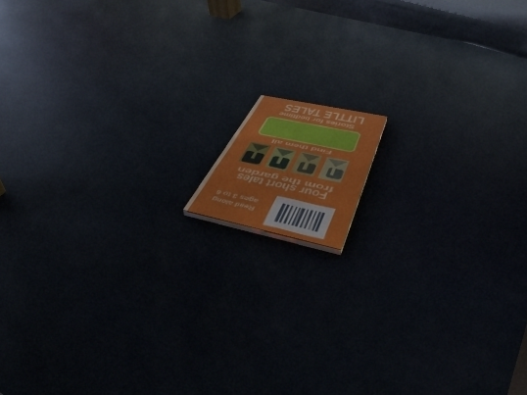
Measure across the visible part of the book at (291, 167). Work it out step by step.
Real size ≈ 13.8 cm
Edge pixels: (223, 150), (364, 186)
Apparent size = sqrt((364 - 223)^2 + (186 - 150)^2) = 146 px
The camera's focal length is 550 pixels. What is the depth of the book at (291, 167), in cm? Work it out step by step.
Distance from the camera = focal length * real size / apparent size = 550 * 13.8 / 146 = 52.0 cm
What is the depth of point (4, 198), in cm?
50.5
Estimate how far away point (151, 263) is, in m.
0.436
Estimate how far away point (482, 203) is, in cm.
47.1
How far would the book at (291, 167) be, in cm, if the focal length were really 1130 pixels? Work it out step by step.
Distance from the camera = focal length * real size / apparent size = 1130 * 13.8 / 146 = 106.8 cm
